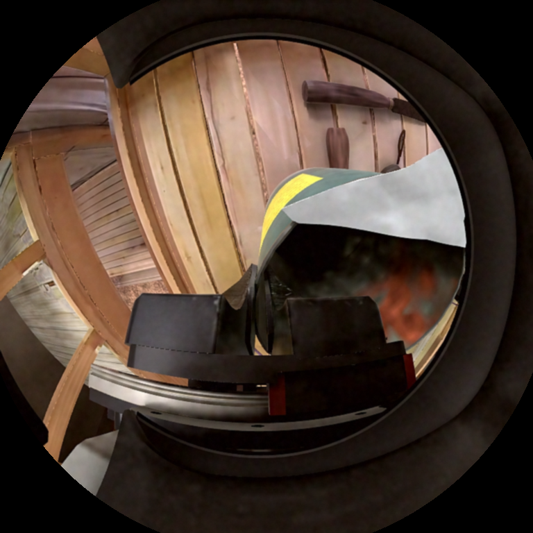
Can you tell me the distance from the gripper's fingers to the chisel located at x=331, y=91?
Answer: Approximately 314 mm.
